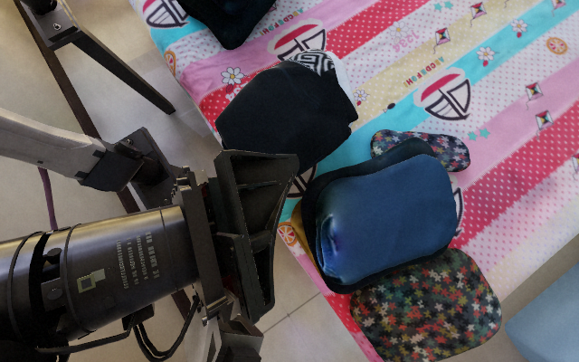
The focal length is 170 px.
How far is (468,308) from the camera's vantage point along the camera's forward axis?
383mm

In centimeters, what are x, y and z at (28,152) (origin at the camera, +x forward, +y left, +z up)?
(21.6, 32.7, 3.6)

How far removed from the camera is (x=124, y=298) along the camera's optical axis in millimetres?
85

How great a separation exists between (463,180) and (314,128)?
46.9 centimetres

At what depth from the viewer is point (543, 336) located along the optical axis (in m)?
0.808

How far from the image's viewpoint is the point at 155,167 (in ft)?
1.306

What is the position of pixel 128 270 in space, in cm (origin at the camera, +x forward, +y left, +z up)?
(8.5, 8.0, -4.4)

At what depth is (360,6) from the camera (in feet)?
1.733

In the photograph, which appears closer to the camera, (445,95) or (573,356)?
(445,95)

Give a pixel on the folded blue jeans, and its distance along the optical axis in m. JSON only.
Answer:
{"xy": [355, 220], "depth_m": 0.326}

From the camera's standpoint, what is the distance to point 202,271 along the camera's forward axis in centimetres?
9.6

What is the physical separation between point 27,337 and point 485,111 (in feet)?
2.717

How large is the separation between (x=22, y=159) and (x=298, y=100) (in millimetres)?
376

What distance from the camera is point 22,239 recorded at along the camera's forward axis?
7.9 centimetres

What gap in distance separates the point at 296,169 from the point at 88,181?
0.343 metres

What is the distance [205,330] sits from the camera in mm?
104

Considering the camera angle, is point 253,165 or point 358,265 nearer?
point 253,165

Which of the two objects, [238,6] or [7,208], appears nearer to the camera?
[238,6]
